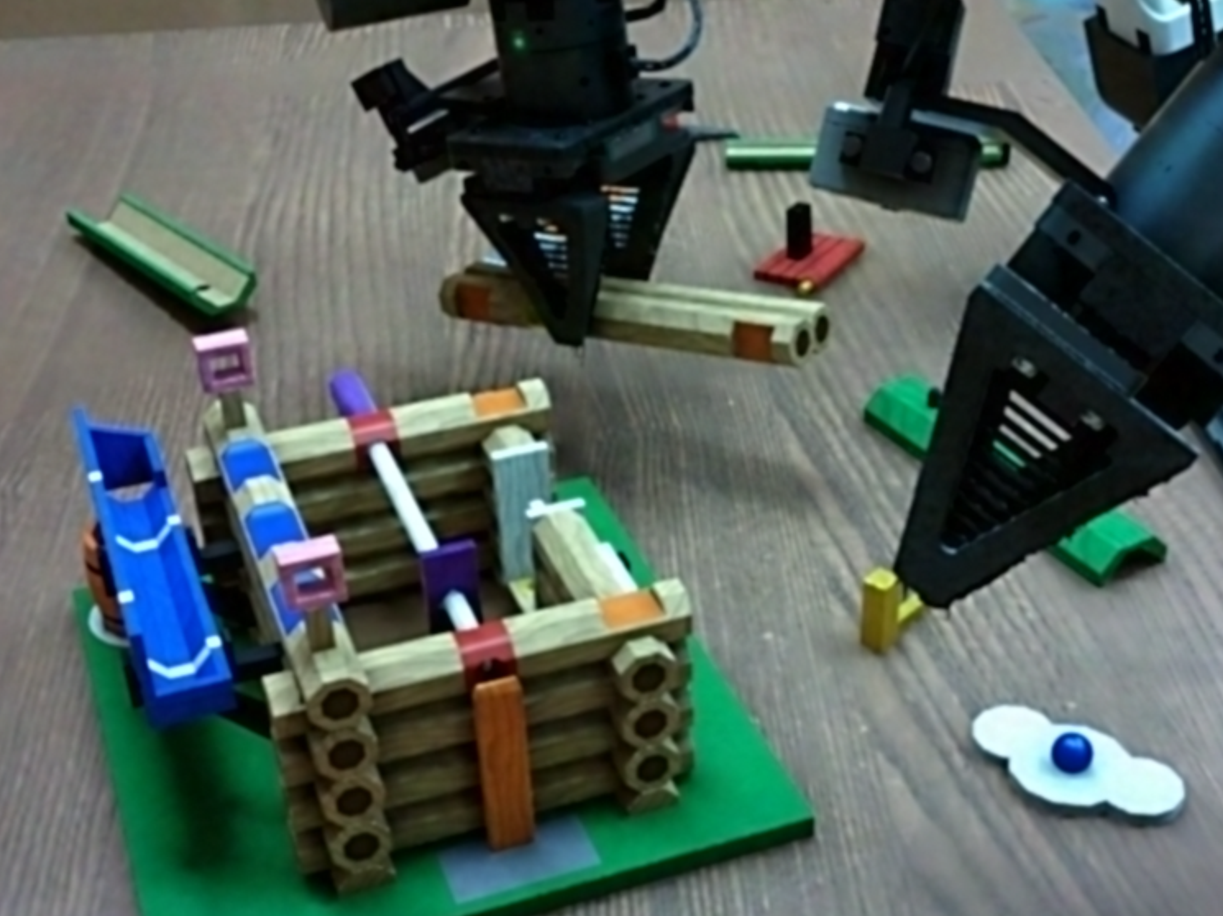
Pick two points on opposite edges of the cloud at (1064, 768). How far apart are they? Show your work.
Actual size ≈ 7.9 cm
Opposite edges: (973, 739), (1181, 806)
Size in the image = √((1181 - 973)² + (806 - 739)²) = 219 px
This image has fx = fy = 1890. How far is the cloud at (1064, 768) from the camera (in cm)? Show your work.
Depth = focal length · actual size / size in the image = 1890 · 7.9 / 219 = 68.2 cm
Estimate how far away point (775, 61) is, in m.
1.34
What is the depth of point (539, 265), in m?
0.84
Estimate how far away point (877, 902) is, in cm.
64.7
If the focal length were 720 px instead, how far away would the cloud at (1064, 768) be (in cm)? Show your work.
Depth = focal length · actual size / size in the image = 720 · 7.9 / 219 = 26.0 cm
